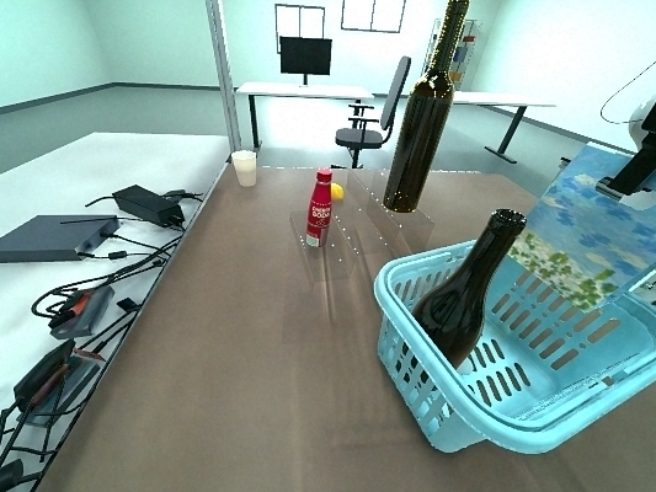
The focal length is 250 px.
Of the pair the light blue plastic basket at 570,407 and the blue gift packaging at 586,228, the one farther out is the blue gift packaging.
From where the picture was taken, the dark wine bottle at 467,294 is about 29.2 cm away.
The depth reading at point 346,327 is 47.9 cm.
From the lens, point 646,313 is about 33.2 cm away.
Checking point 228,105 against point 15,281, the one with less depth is point 15,281.
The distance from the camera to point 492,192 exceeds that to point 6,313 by 56.6 cm.
